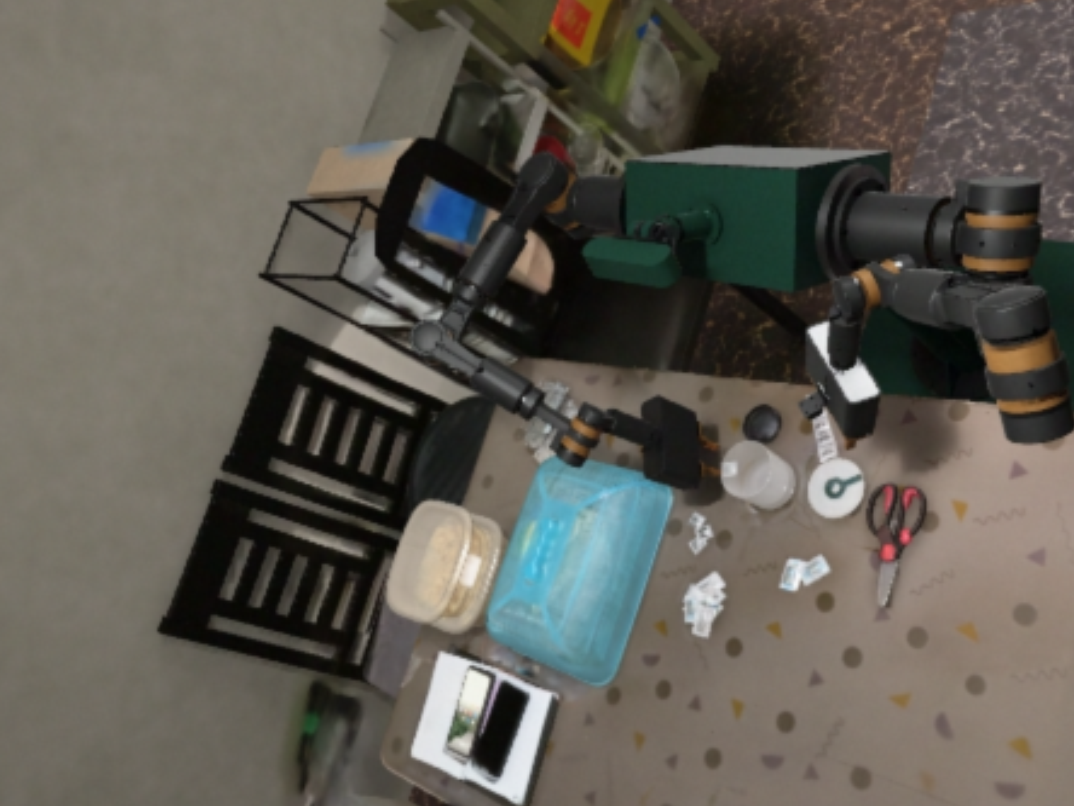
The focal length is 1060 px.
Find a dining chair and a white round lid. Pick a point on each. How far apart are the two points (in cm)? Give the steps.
Dining chair: at (289, 369), depth ≈ 265.4 cm
White round lid: at (835, 490), depth ≈ 173.1 cm
Gap in the image plane ≈ 110.7 cm
Depth gap = 265.4 − 173.1 = 92.3 cm
Distance = √(gap in the image plane² + depth gap²) = √(110.7² + 92.3²) = 144.1 cm
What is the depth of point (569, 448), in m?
1.70
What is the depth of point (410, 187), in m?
2.33
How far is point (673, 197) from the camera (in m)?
1.60
